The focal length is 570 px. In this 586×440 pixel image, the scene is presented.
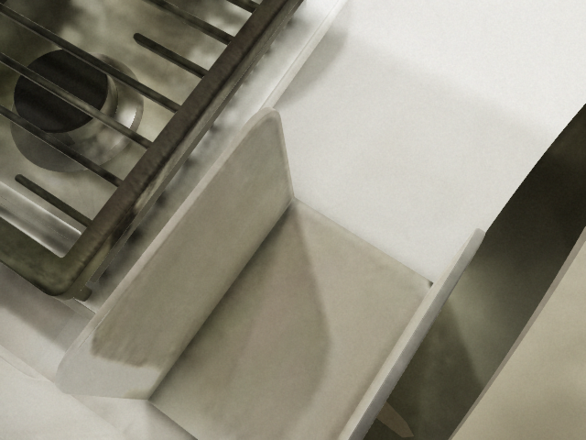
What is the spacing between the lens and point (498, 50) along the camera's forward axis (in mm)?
470

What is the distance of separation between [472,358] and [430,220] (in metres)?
0.103

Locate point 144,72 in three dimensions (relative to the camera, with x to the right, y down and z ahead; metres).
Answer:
(-0.130, -0.128, 0.499)

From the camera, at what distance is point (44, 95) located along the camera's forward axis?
0.453 metres

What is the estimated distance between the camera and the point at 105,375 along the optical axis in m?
0.299

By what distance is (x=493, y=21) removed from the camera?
480mm

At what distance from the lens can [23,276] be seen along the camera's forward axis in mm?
379

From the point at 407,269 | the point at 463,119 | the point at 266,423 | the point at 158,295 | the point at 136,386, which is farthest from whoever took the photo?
the point at 463,119

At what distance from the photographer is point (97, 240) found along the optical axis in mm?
384

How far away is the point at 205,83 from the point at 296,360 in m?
0.209

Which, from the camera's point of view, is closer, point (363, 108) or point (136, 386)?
point (136, 386)

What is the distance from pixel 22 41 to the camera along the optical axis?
0.517 m

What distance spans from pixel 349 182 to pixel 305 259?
0.232 feet

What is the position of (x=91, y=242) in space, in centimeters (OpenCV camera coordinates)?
(-13.5, 1.5, 38.4)

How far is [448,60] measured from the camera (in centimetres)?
46.9

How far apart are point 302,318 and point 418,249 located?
0.099 meters

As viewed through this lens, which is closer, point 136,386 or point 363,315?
point 136,386

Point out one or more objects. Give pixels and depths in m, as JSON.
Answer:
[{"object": "open rectangular holder", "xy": [245, 343], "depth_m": 0.397}]
